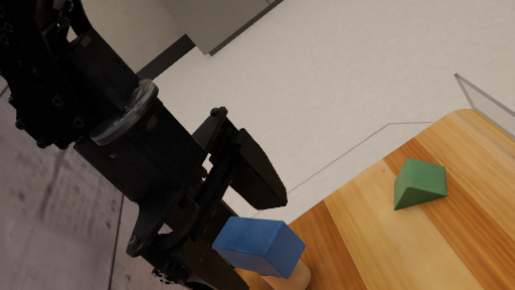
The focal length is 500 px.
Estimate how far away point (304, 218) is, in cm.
41.8
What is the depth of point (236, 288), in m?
0.257
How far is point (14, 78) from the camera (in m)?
0.208
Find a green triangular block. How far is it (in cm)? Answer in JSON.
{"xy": [411, 189], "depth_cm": 34.2}
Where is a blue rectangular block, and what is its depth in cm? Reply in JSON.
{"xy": [271, 241], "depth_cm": 32.6}
